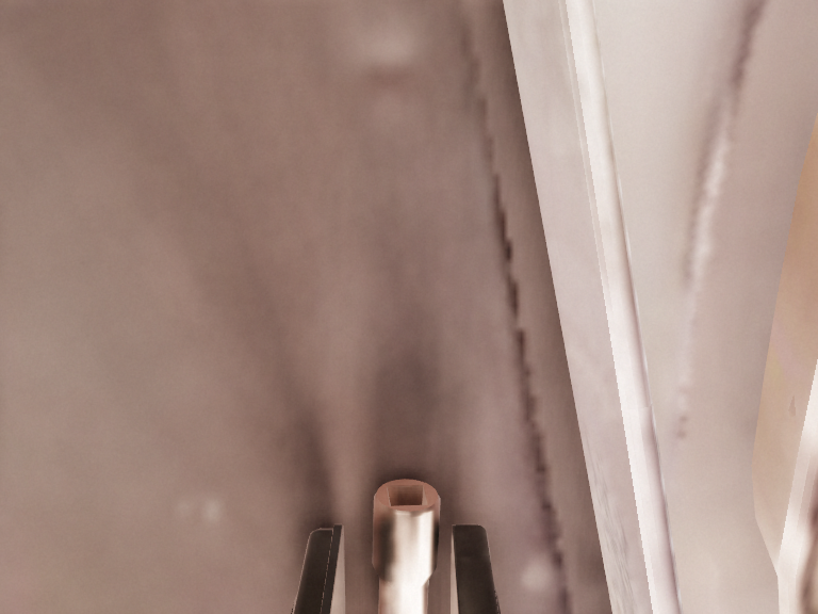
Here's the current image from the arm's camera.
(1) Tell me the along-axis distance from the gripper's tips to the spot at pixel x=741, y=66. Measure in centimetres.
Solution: Around 1.1 centimetres
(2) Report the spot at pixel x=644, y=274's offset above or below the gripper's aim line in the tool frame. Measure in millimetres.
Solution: Up 55 millimetres
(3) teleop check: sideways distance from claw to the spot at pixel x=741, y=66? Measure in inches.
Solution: Right 2.4 inches
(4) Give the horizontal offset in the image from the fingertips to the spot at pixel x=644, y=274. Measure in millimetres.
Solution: Right 45 millimetres
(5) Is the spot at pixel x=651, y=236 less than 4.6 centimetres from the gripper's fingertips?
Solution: No
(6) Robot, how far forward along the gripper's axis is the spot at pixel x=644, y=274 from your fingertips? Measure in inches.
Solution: Around 0.3 inches
